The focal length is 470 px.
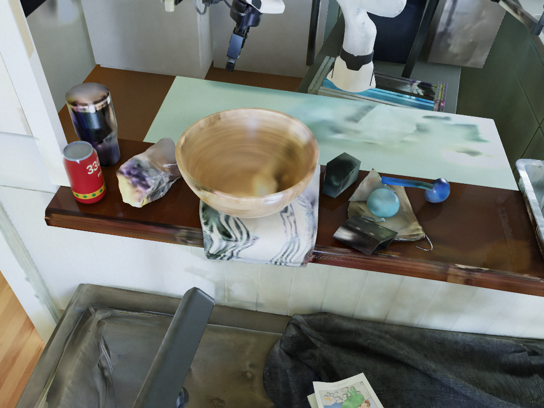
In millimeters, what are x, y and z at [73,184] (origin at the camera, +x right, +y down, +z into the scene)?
(-395, -38, 928)

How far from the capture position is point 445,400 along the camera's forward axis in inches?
43.22

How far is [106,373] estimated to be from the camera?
1.179m

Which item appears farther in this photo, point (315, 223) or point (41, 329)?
point (41, 329)

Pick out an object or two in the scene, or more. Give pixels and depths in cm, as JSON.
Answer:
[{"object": "wooden bowl", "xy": [240, 174], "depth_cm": 103.6}, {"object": "purple yellow chunk", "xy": [141, 186], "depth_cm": 92.6}, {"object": "blue ladle", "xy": [438, 187], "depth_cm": 98.4}, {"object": "red soda can", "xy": [85, 164], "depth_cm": 89.5}, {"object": "dark tumbler", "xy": [86, 114], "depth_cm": 93.4}]

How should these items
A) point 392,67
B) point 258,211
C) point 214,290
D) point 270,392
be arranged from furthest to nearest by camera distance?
1. point 392,67
2. point 214,290
3. point 270,392
4. point 258,211

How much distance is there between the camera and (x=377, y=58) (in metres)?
2.012

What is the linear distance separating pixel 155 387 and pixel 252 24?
0.852 metres

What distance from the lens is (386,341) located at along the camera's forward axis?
3.858 ft

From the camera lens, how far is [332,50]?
207.6 centimetres

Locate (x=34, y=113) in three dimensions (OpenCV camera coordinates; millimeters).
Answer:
(-440, -168, 866)

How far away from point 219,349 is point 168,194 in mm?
412

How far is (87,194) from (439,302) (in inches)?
32.58

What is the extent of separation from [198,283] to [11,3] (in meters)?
0.729

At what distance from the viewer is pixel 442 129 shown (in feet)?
4.924

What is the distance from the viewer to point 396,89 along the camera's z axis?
1884 millimetres

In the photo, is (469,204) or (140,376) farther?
(140,376)

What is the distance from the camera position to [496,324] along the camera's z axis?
1144 millimetres
